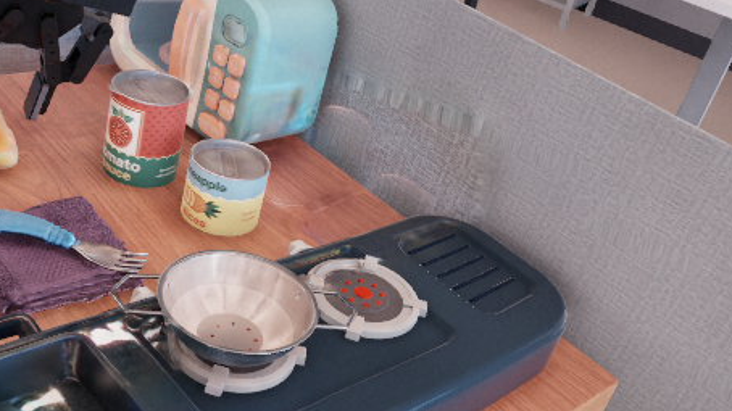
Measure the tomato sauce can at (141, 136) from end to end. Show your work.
Actual size ≈ 10.3 cm
Opposite edges: (133, 186), (153, 71)
Size in pixels = sqrt((153 - 133)^2 + (186 - 71)^2) = 117 px
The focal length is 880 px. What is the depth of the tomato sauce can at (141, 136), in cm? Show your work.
Distance = focal length * actual size / size in pixels = 880 * 10.3 / 117 = 77.5 cm
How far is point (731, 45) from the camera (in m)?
2.214
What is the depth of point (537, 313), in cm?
64.4
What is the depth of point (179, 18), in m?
0.805
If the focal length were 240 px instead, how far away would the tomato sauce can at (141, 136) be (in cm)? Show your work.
Distance = focal length * actual size / size in pixels = 240 * 10.3 / 117 = 21.1 cm
